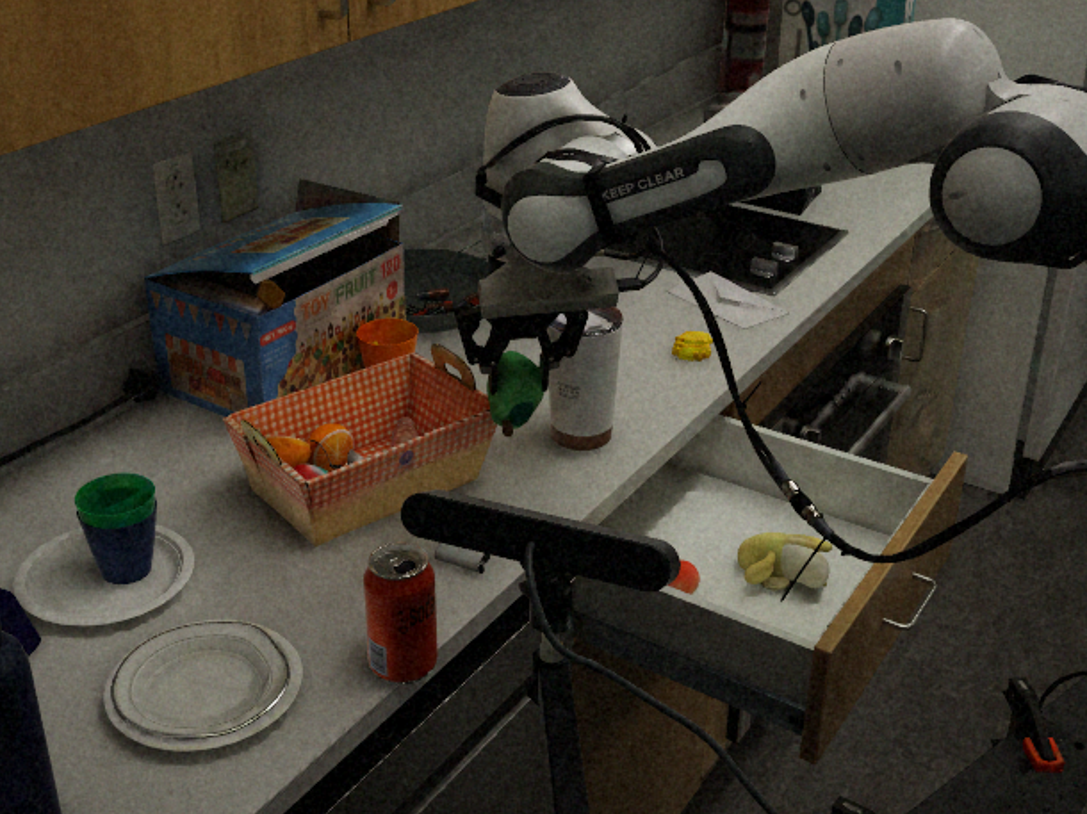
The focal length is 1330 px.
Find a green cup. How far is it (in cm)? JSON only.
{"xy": [107, 501], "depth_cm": 139.2}
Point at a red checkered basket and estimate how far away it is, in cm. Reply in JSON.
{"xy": [437, 408], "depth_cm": 158.7}
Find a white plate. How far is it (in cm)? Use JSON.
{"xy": [50, 579], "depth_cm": 138.2}
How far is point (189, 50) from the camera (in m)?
1.205
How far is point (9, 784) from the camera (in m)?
1.020
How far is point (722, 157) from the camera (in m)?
1.056
